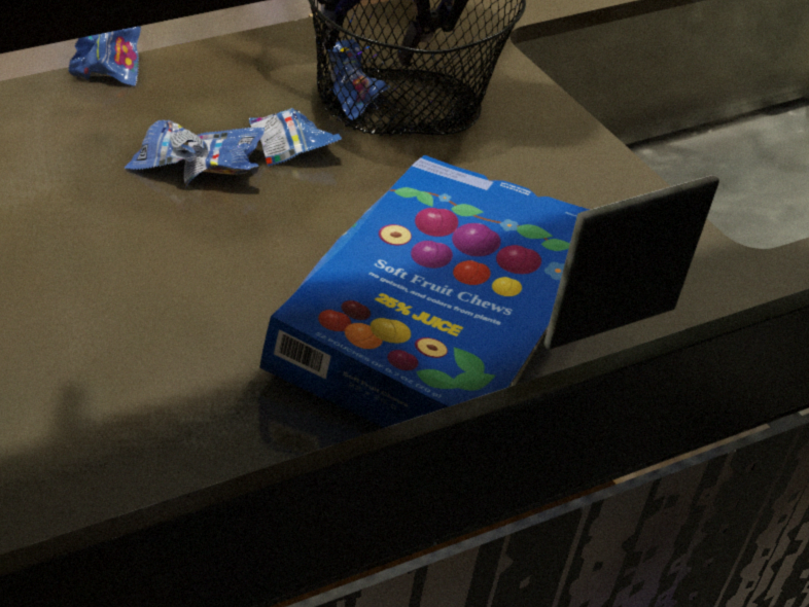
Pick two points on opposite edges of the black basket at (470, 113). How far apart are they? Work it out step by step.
Real size ≈ 17.8 cm
Opposite edges: (317, 75), (508, 37)
Size in the image = √((508 - 317)² + (75 - 37)²) = 195 px
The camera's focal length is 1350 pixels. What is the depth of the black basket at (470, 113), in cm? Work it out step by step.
Depth = focal length × real size / size in the image = 1350 × 17.8 / 195 = 123.2 cm
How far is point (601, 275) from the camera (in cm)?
79.7
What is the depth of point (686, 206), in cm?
78.8
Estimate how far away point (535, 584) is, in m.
1.033
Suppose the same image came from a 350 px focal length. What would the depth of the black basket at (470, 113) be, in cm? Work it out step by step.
Depth = focal length × real size / size in the image = 350 × 17.8 / 195 = 31.9 cm
